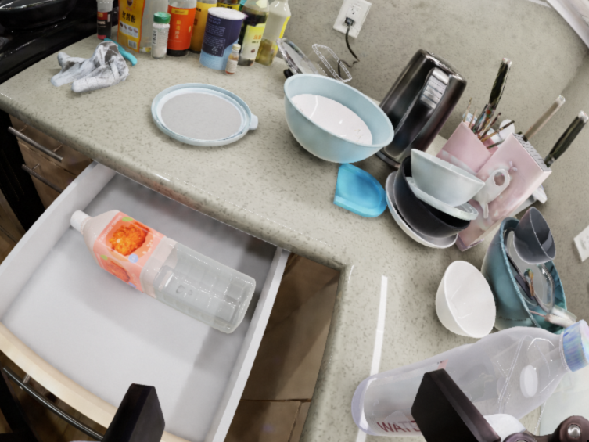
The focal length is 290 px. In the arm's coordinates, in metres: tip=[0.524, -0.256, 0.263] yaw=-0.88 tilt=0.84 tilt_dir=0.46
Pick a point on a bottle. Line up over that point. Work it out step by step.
Bottle: at (189, 274)
Spot straight below the gripper: (203, 392)
Offset right in the picture ≈ -0.037 m
Offset up in the picture ≈ 0.151 m
Picture right, in the arm's axes = (cos(yaw), sin(yaw)) = (cos(-0.88), sin(-0.88)) = (0.637, -0.771)
Picture up, in the arm's axes = (-sin(yaw), cos(yaw)) = (0.771, 0.637)
Move = offset right × picture right + offset up × picture up = -0.037 × (0.637, -0.771) + 0.151 × (0.771, 0.637) = (0.093, 0.125) m
Target = tip + move = (0.524, -0.256) + (0.093, 0.125) = (0.617, -0.131) m
Distance to move = √(0.093² + 0.125²) = 0.156 m
Lined up before the move (within 0.02 m)? 0.156 ≥ 0.02, so no
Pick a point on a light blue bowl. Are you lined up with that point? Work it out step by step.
Light blue bowl: at (315, 137)
Spot straight below the gripper: (203, 392)
Offset right in the picture ≈ 0.118 m
Offset up in the picture ≈ 0.346 m
Picture right, in the arm's axes = (cos(yaw), sin(yaw)) = (cos(-0.88), sin(-0.88)) = (0.637, -0.771)
Picture up, in the arm's axes = (-sin(yaw), cos(yaw)) = (0.771, 0.637)
Move = offset right × picture right + offset up × picture up = 0.118 × (0.637, -0.771) + 0.346 × (0.771, 0.637) = (0.342, 0.129) m
Target = tip + move = (0.524, -0.256) + (0.342, 0.129) = (0.866, -0.127) m
Distance to move = √(0.342² + 0.129²) = 0.366 m
Lined up (within 0.02 m)? 0.366 ≥ 0.02, so no
